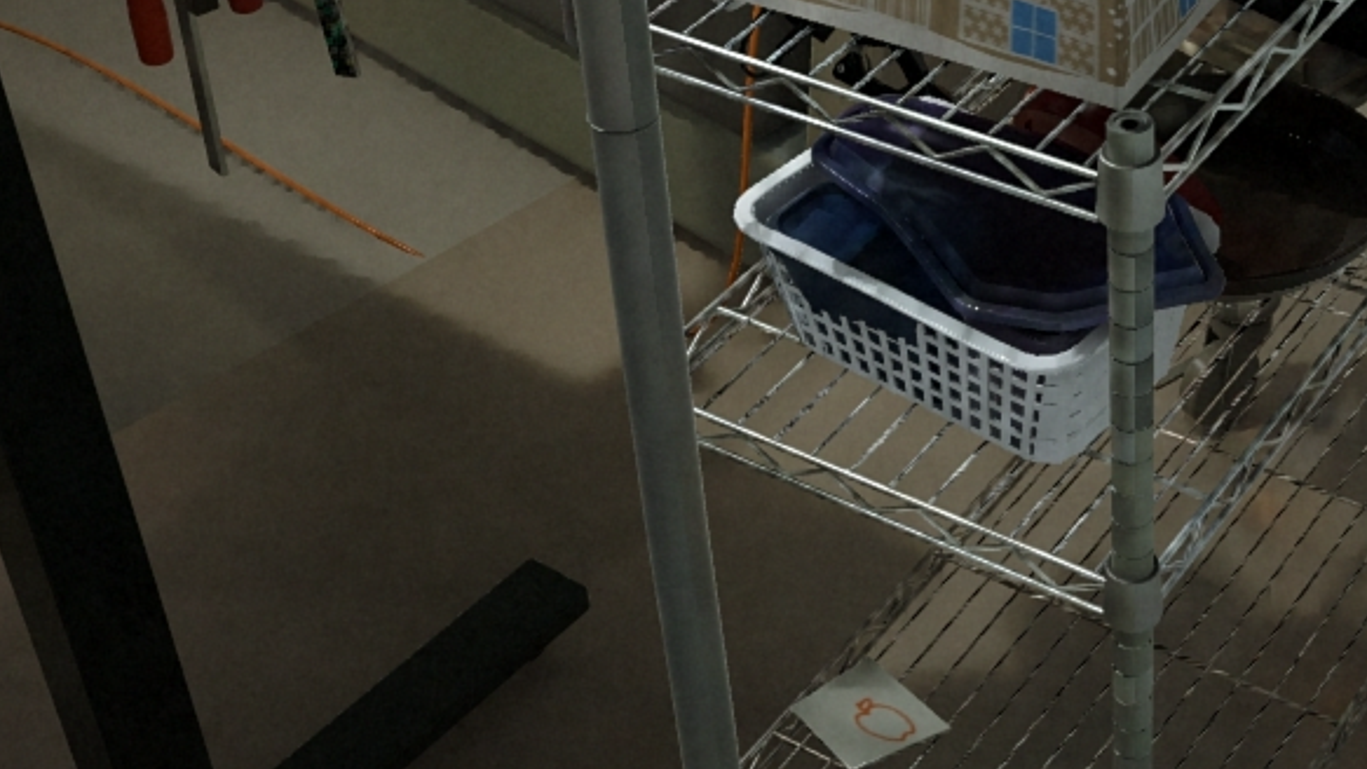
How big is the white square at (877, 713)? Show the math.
Physical span ≈ 8.6 cm
Endpoints: (826, 747), (911, 692)
Span in pixels = √((911 − 826)² + (747 − 692)²) = 101 px
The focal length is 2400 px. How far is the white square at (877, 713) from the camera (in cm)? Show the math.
Distance = focal length × physical span / span in pixels = 2400 × 8.6 / 101 = 204.4 cm
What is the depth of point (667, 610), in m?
1.126
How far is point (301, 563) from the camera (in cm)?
246.8
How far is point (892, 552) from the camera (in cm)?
246.1
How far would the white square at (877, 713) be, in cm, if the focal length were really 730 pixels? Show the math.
Distance = focal length × physical span / span in pixels = 730 × 8.6 / 101 = 62.2 cm
